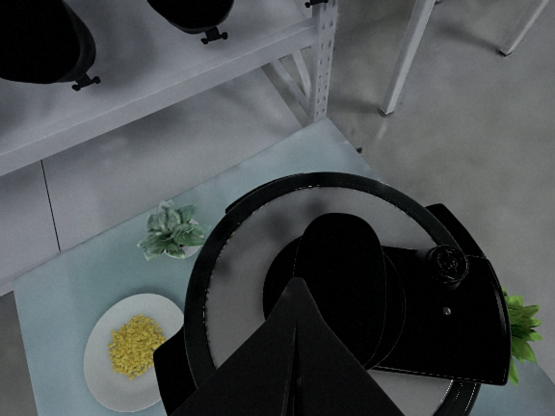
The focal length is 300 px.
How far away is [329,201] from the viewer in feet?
0.864

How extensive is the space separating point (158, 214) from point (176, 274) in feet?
0.344

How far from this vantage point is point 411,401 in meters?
0.200

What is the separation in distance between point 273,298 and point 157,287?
33.3cm

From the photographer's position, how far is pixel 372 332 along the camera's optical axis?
176 mm

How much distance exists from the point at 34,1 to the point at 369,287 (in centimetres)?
54.2

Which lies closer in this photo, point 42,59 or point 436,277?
point 436,277

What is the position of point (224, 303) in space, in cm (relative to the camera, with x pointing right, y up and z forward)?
(-4.0, -7.4, 23.6)

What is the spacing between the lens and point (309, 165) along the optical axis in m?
0.555

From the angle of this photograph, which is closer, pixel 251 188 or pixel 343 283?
pixel 343 283

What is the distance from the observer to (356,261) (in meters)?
0.191

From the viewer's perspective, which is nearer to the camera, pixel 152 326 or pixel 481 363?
pixel 481 363

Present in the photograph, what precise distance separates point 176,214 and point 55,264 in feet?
0.798

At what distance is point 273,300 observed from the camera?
21.8 centimetres

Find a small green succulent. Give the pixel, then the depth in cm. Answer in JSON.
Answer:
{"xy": [171, 229], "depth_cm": 44.9}

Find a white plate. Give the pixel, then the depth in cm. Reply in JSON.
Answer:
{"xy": [101, 377], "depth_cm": 43.2}

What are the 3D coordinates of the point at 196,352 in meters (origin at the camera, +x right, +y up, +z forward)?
(-0.061, -0.108, 0.228)

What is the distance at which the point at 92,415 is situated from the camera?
0.423 meters

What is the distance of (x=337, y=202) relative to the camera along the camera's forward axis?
10.33 inches
